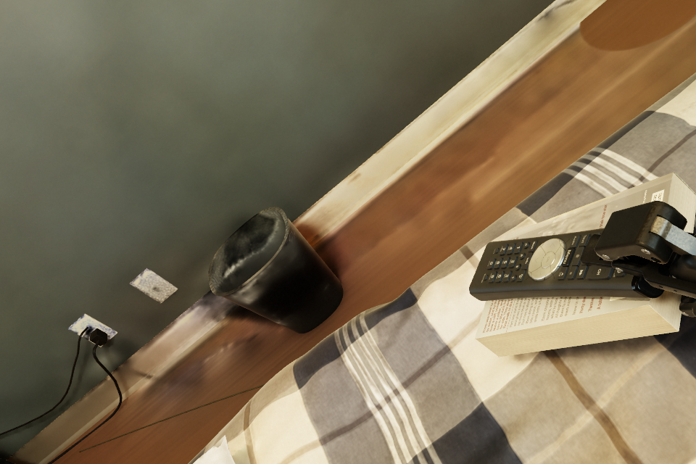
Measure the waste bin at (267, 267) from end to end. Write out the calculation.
Real size ≈ 32.5 cm
Endpoints: (233, 233), (311, 330)
Size in the image = √((311 - 233)² + (330 - 233)²) = 124 px
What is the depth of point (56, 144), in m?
1.634
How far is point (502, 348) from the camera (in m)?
0.561
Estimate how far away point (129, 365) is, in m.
2.102
